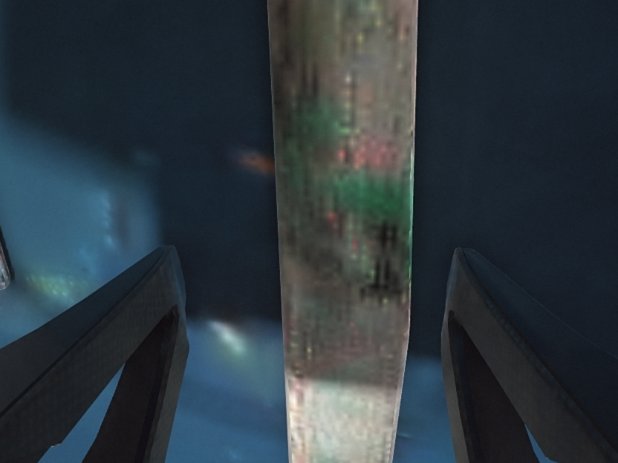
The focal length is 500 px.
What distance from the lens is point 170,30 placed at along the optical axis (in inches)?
3.91

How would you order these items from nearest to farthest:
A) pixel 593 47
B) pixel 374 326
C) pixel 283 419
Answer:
1. pixel 593 47
2. pixel 374 326
3. pixel 283 419

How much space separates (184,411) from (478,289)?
0.10 m

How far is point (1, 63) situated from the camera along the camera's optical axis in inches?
4.35

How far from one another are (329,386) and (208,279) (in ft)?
0.13

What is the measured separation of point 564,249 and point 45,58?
117 mm

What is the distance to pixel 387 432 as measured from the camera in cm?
12.3

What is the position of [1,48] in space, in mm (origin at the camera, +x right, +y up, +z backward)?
(-68, 40, -109)

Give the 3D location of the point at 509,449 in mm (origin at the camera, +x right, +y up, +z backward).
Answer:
(33, -36, -84)

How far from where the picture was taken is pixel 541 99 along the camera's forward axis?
3.57 inches

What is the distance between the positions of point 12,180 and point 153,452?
79 millimetres

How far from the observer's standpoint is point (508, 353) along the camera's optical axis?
0.223 feet

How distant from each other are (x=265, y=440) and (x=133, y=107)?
0.10 m

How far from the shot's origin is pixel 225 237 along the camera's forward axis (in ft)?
0.39

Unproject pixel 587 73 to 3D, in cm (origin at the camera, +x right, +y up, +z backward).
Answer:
(4.9, 2.8, -8.7)

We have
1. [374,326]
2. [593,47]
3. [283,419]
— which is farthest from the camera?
[283,419]

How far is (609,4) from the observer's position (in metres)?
0.08

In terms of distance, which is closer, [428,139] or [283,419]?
[428,139]

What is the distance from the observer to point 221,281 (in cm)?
12.5

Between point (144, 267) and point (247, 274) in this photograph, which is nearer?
point (144, 267)

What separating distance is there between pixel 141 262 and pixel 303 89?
0.04m

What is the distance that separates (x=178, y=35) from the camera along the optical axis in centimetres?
9.9

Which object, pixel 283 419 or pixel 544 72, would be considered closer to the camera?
pixel 544 72
